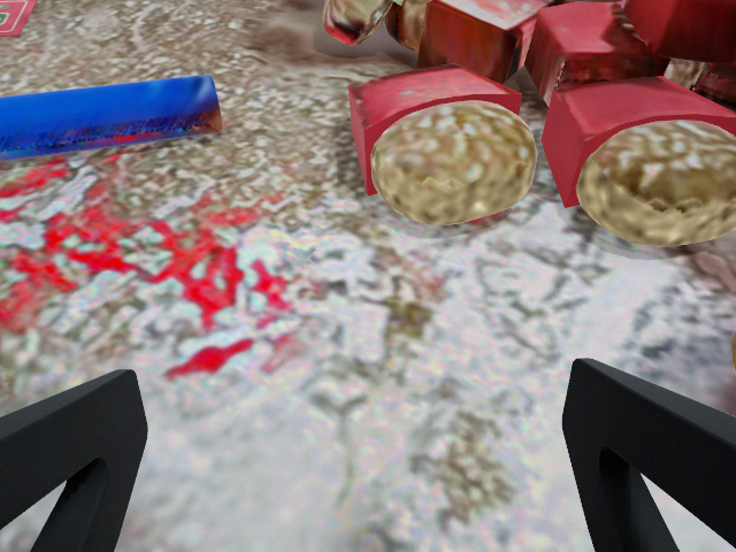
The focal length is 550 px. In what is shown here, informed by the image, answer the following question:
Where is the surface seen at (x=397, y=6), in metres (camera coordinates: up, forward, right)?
(0.154, 0.316, 0.017)

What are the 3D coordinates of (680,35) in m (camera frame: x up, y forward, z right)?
(0.114, 0.263, 0.148)

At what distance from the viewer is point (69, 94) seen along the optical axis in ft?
0.815

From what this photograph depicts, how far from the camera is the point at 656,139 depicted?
0.748 ft

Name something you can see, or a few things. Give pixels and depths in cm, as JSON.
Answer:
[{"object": "blue cylinder", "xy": [84, 123], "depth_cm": 24.8}]

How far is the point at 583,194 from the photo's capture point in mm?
237

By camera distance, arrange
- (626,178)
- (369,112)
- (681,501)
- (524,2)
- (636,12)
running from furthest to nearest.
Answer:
1. (524,2)
2. (636,12)
3. (369,112)
4. (626,178)
5. (681,501)

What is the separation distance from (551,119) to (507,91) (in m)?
0.034

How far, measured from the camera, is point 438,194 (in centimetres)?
21.7

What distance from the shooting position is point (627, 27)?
11.52 inches

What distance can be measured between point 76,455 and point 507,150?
19.0 cm

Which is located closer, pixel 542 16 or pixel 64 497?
pixel 64 497

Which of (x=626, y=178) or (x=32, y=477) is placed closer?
(x=32, y=477)

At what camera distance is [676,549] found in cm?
7.3

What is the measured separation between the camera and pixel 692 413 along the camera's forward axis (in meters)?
0.061

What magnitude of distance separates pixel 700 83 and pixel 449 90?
0.136 meters

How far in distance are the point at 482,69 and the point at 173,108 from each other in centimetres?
16.8

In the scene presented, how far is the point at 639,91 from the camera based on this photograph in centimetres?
25.7
